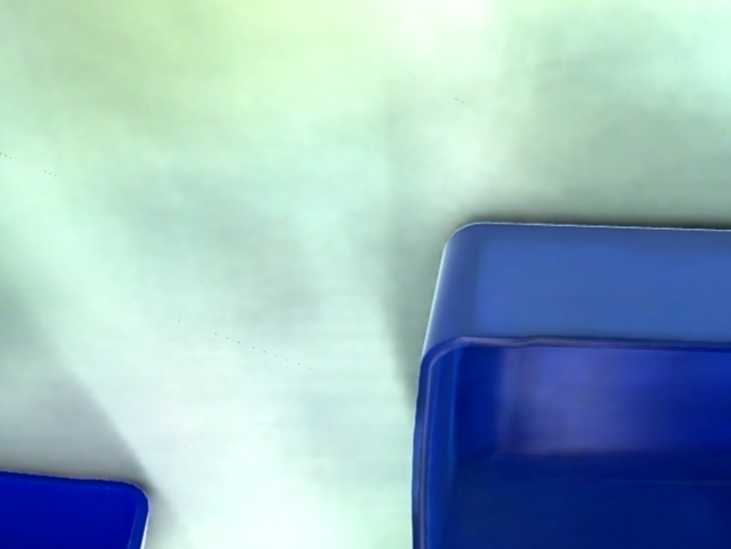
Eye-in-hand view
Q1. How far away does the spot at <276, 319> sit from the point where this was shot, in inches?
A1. About 6.8 inches.

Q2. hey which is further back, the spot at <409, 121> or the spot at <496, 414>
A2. It's the spot at <496, 414>.

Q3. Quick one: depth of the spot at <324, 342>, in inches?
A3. It's roughly 6.9 inches from the lens.

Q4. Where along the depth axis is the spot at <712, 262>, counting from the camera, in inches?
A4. Maybe 5.5 inches.

